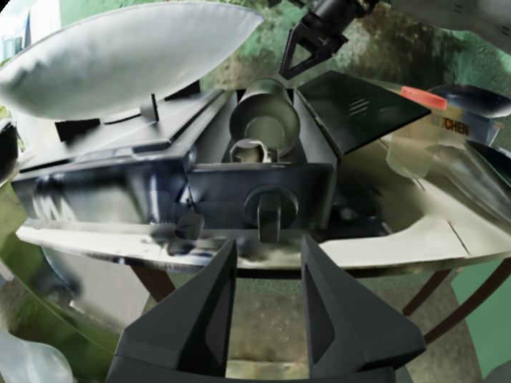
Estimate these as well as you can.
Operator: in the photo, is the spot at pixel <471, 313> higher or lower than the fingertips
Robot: Lower.
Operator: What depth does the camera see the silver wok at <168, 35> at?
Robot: Roughly 106 mm.
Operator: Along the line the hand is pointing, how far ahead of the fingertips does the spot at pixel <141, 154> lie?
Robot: Roughly 42 mm.
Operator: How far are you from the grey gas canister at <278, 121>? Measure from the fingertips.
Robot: Roughly 116 mm.
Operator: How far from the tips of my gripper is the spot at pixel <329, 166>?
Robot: Roughly 59 mm.
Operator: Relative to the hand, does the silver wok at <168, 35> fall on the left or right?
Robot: Left.
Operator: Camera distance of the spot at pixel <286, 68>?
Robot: Roughly 290 mm.
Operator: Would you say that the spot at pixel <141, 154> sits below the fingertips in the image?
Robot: No.
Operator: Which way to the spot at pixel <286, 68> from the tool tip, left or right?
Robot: Right.
